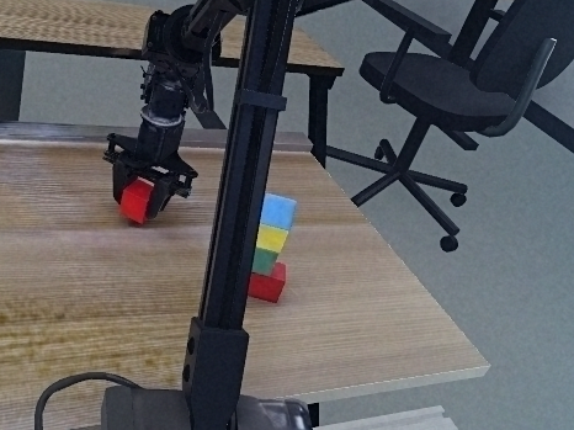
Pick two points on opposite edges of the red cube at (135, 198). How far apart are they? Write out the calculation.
Physical size ≈ 4.3 cm
Endpoints: (131, 219), (140, 179)
Apparent size = √((140 - 131)² + (219 - 179)²) = 41 px
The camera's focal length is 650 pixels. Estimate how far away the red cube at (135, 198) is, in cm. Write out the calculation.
Depth = focal length · physical size / apparent size = 650 · 4.3 / 41 = 68.2 cm
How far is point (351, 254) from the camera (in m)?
0.760
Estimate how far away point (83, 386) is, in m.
0.512
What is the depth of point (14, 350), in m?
0.523
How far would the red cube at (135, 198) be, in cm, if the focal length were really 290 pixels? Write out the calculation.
Depth = focal length · physical size / apparent size = 290 · 4.3 / 41 = 30.4 cm
